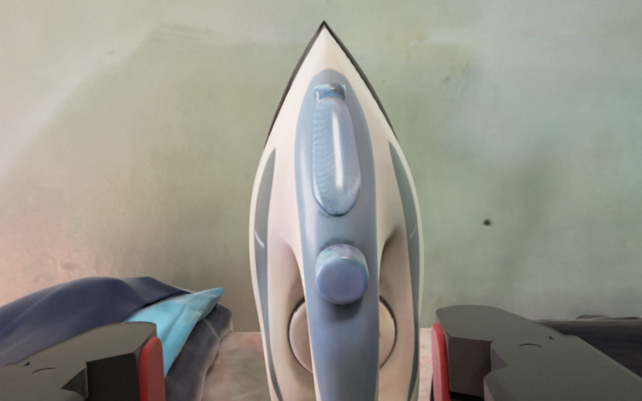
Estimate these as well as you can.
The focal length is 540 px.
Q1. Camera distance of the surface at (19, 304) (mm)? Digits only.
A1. 414

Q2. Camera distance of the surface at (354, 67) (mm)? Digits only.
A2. 295

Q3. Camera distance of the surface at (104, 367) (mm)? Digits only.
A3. 163

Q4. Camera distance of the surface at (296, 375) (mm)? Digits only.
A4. 296

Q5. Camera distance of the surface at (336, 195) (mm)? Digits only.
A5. 212

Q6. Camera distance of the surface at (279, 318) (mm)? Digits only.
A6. 291

